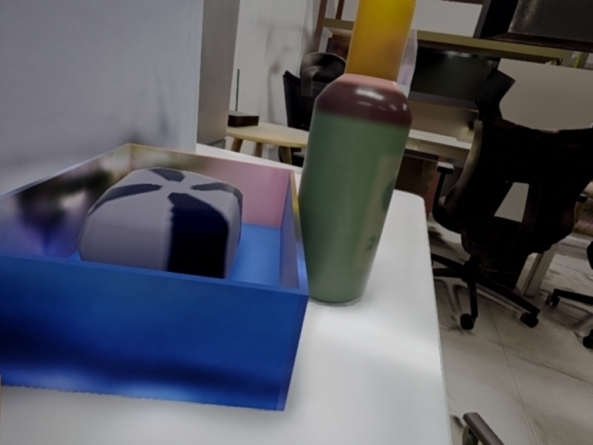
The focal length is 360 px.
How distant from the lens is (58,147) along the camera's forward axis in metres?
0.209

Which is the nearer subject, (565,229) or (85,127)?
(85,127)

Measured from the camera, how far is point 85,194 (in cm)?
19.7

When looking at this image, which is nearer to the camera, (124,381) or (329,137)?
(124,381)

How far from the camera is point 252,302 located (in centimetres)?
11.1

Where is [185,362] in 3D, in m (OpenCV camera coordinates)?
(-0.037, 0.046, 0.119)

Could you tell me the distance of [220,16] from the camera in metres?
0.920

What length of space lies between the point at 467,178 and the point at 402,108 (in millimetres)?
1573

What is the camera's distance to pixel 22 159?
19.1 centimetres

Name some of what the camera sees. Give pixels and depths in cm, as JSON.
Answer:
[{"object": "router", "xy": [245, 119], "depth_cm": 143.7}, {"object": "green bottle", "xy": [346, 115], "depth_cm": 16.6}]

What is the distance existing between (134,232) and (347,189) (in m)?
0.098

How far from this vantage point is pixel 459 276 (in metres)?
1.873

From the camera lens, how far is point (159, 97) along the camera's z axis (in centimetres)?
28.0

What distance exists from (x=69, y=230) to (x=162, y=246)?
2.76 inches

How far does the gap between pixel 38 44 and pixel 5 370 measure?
160mm

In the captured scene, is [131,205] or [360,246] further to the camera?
[360,246]

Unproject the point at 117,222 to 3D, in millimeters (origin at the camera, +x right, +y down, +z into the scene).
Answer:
(-76, 0, 151)

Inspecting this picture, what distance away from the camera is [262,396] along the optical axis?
125mm
